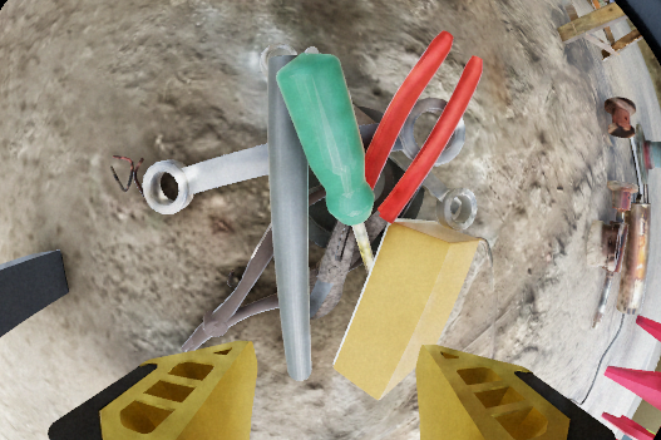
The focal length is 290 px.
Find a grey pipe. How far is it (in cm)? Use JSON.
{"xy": [294, 277], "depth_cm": 19.1}
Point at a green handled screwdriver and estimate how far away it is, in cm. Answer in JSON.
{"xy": [320, 83], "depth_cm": 11.1}
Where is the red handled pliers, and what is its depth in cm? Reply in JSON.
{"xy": [452, 119], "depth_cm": 17.1}
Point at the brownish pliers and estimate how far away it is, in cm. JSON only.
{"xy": [215, 326], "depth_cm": 22.0}
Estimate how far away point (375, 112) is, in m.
0.216
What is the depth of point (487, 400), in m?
0.057
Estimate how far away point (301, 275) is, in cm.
19.3
